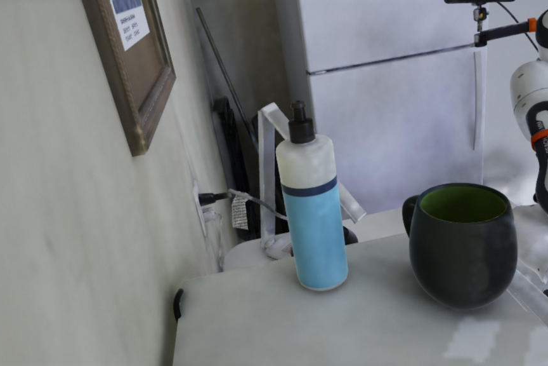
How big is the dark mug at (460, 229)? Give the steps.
True span ≈ 12.9 cm
Edges: (452, 183), (474, 308)
Apparent span = √((474 - 452)² + (308 - 183)²) = 127 px
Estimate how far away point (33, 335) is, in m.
0.236
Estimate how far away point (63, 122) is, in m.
0.334
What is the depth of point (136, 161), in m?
0.526
